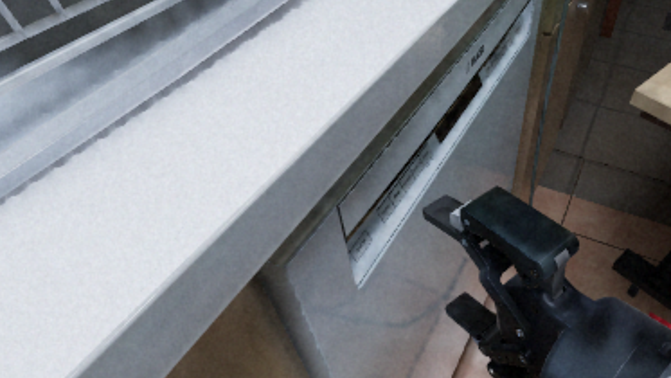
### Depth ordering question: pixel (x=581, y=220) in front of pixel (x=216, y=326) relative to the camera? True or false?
false

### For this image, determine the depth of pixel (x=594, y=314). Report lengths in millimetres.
approximately 193 mm

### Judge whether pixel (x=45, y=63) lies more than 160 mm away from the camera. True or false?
true

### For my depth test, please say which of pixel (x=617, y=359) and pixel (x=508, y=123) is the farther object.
pixel (x=508, y=123)

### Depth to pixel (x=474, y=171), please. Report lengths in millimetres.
approximately 589 mm

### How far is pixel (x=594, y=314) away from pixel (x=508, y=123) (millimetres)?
approximately 544 mm

